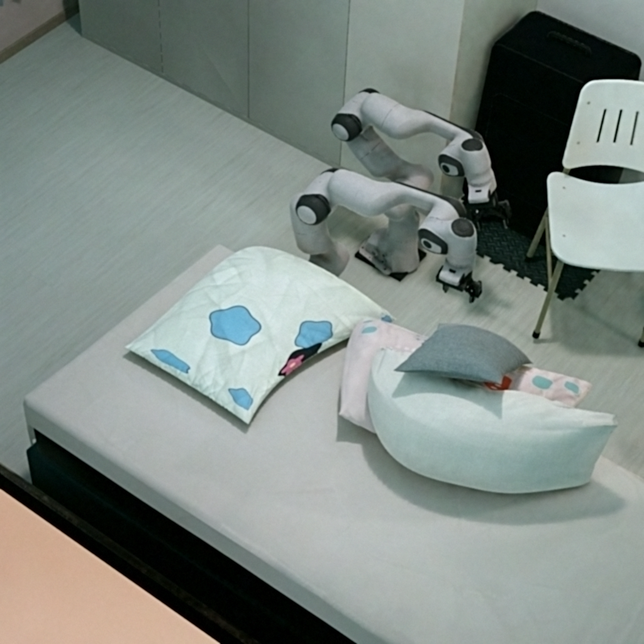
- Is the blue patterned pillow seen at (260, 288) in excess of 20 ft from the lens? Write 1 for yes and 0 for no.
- 0
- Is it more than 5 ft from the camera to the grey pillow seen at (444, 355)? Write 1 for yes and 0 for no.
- 1
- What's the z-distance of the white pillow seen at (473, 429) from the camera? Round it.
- I'd say 13 ft.
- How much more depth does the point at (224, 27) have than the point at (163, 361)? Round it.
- 4 ft behind.
